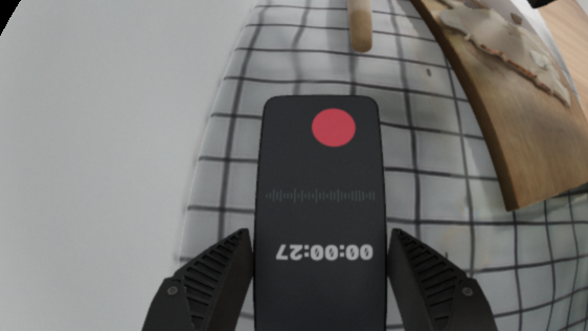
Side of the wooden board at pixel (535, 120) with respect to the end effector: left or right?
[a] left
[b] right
b
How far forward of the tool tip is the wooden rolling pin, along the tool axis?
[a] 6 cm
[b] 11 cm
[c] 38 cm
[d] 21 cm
b
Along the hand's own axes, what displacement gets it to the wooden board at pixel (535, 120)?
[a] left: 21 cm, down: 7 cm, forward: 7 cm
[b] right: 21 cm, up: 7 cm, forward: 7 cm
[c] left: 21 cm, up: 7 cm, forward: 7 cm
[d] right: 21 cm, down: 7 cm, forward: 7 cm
b
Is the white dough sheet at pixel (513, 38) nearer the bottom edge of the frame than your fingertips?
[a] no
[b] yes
a
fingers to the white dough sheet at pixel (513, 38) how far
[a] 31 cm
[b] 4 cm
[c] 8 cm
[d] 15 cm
a
